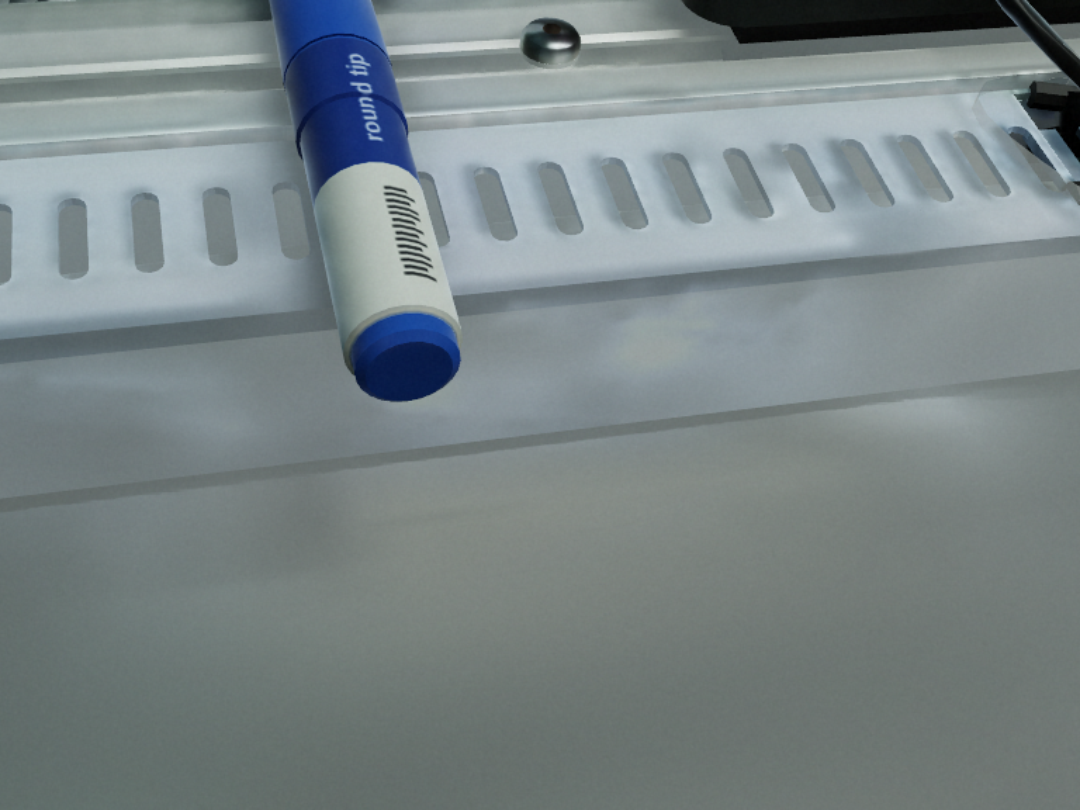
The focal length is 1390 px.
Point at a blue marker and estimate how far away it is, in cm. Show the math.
Pixel: (363, 252)
Opposite edges: (317, 230), (426, 206)
Size in pixels = √((426 - 317)² + (230 - 206)²) = 112 px
Real size ≈ 1.6 cm
Depth = focal length · real size / size in pixels = 1390 · 1.6 / 112 = 19.9 cm
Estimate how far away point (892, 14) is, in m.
0.260
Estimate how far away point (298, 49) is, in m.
0.221
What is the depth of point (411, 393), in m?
0.191
